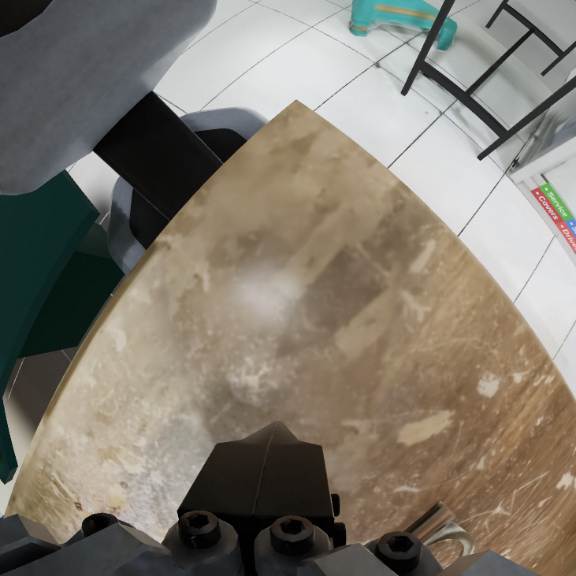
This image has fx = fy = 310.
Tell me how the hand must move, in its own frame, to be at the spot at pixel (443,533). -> Shift 3.2 inches right, 3.0 inches down and 0.7 inches forward.
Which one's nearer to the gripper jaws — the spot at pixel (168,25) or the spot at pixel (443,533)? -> The nearer one: the spot at pixel (443,533).
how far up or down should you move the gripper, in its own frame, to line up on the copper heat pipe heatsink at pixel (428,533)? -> It's 2.8 inches down.
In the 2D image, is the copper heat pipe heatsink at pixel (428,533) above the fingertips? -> No.
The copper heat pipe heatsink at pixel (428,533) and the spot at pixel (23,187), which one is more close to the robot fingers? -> closer: the copper heat pipe heatsink at pixel (428,533)
